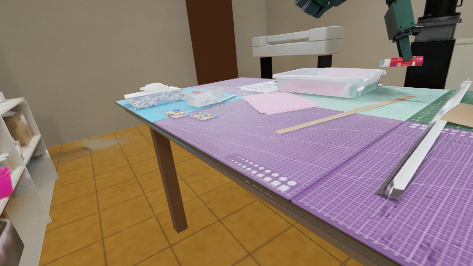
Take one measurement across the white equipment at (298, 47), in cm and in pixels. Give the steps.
Actual span ≈ 22.6 cm
Endpoints: (297, 31), (299, 56)
Span in pixels = √((299 − 297)² + (56 − 31)²) = 25 px
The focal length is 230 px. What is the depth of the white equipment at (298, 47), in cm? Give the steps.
Distance from the camera = focal length × actual span ÷ span in pixels = 230 × 22.6 ÷ 25 = 207.9 cm
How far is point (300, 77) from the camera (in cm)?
94.1
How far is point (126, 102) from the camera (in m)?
1.171
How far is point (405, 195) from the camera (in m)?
0.315
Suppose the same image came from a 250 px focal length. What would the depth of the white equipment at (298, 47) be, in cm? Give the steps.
Distance from the camera = focal length × actual span ÷ span in pixels = 250 × 22.6 ÷ 25 = 226.0 cm
